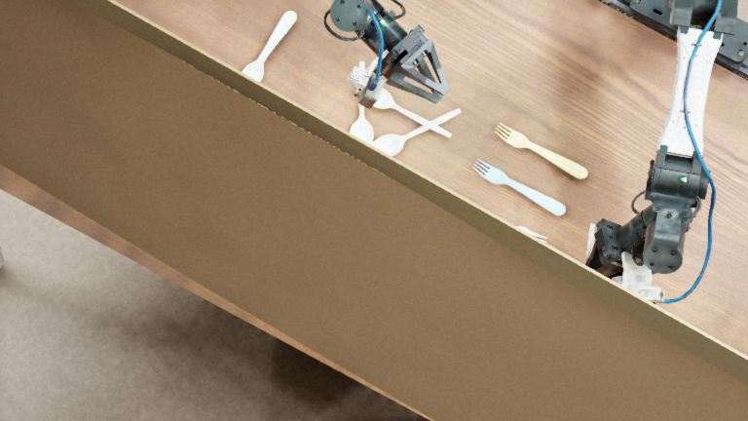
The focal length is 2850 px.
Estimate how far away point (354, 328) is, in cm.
410.4
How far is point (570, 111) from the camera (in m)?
4.45
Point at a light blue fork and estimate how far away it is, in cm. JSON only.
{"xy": [501, 178], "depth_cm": 439.9}
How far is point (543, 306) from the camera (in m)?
3.63
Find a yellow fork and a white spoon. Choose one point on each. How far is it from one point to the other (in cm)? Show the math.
Yellow fork: pixel (519, 138), depth ≈ 443.0 cm
White spoon: pixel (382, 104), depth ≈ 445.2 cm
Difference across the image ≈ 22.0 cm
Depth difference = 445.2 - 443.0 = 2.2 cm
Total distance = sqrt(difference across the image^2 + depth difference^2) = sqrt(22.0^2 + 2.2^2) = 22.1 cm
